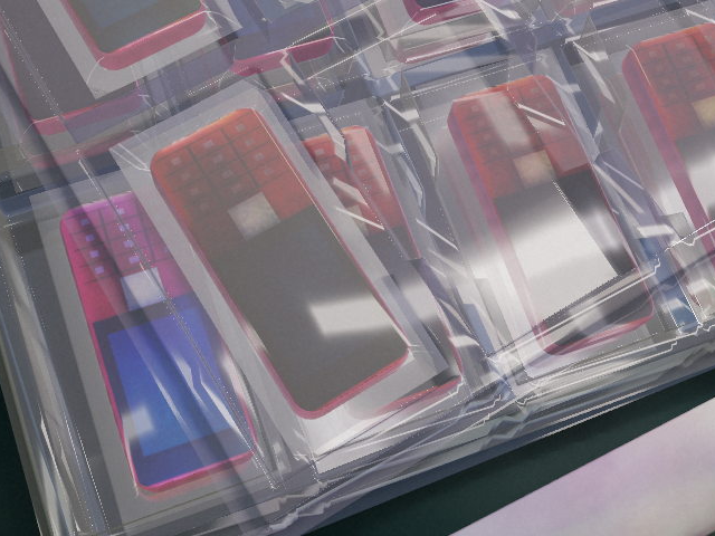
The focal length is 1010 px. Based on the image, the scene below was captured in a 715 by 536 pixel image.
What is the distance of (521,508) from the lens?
0.409m

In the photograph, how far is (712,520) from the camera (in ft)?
1.356

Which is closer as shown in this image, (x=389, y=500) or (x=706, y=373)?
(x=389, y=500)

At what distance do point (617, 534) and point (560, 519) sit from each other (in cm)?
2.4

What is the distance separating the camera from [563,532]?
0.407m

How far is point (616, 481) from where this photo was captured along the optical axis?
41.5 centimetres

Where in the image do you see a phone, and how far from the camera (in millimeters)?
[285, 250], 359 millimeters

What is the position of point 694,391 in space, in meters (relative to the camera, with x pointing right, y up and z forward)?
(0.144, -0.053, 0.432)

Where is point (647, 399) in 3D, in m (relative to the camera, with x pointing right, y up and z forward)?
(0.123, -0.056, 0.430)

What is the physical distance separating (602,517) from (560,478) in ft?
0.074

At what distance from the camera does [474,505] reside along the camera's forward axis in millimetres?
411

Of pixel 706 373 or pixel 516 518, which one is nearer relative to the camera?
pixel 516 518

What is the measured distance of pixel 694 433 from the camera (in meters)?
0.424

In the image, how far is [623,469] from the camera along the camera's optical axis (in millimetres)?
417

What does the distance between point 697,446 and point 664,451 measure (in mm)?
15

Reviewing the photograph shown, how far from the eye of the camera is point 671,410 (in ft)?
1.408
